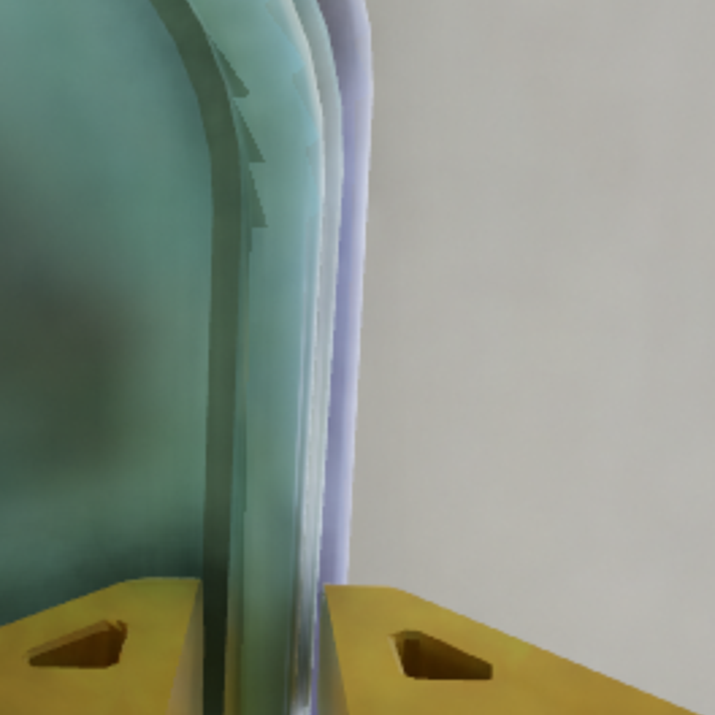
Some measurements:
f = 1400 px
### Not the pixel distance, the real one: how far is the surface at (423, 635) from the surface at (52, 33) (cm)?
I'd say 4.2 cm.

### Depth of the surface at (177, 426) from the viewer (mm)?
92 mm or so.

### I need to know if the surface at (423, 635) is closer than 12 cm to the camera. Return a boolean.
True

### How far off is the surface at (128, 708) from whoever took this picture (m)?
Close to 0.075 m.

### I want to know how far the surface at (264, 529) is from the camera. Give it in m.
Looks like 0.088 m.

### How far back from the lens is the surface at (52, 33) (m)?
Approximately 0.082 m.

